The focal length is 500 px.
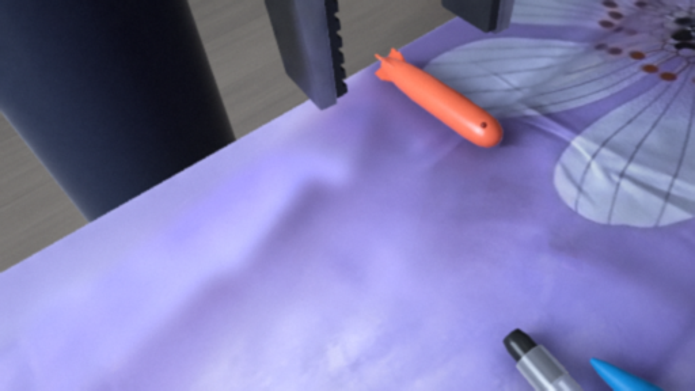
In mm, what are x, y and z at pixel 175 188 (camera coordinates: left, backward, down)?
(68, -195, -3)

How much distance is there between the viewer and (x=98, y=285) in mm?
168

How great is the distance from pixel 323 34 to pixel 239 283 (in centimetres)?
9.1

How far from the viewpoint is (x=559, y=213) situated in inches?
6.71

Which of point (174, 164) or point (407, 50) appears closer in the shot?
point (407, 50)

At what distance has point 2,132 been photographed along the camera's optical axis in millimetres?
1054

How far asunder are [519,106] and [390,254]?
0.302 feet

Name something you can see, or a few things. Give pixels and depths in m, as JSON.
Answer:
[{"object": "translucent grey pen", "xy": [542, 365], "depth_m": 0.128}]

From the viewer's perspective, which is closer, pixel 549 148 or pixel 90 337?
pixel 90 337

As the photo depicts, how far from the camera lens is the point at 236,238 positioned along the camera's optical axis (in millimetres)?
176

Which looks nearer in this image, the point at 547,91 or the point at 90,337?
the point at 90,337

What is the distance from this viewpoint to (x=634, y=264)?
15.5cm

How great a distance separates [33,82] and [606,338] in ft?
1.252

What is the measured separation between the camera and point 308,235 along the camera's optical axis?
6.85 inches

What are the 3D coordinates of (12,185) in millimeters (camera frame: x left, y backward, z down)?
(637, -943, -19)

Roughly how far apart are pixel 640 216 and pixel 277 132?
14.0 centimetres

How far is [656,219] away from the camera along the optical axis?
165 millimetres

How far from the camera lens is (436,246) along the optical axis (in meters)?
0.166
